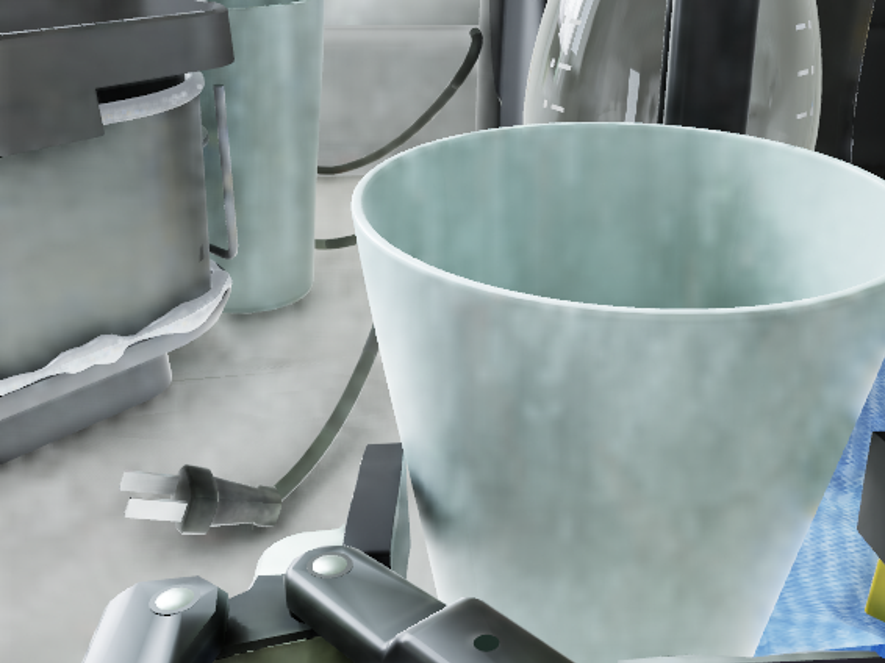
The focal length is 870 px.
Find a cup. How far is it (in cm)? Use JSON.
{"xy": [590, 352], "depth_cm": 10.5}
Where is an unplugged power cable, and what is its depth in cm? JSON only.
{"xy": [258, 505], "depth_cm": 25.4}
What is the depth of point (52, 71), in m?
0.227
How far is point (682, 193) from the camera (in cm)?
17.8
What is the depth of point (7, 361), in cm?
25.4
